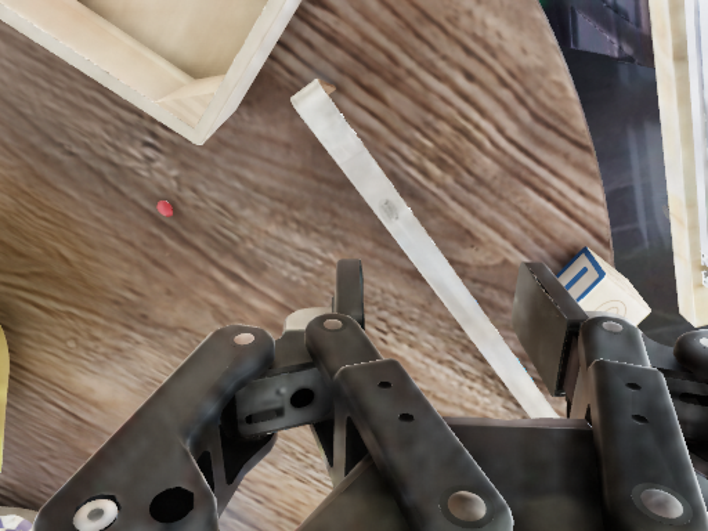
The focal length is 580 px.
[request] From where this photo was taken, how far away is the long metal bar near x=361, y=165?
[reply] 8.8 in.
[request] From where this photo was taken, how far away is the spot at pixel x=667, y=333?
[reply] 59.1 in.
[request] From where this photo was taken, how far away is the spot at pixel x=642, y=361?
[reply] 4.5 in.
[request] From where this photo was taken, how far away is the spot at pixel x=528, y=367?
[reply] 12.2 in.
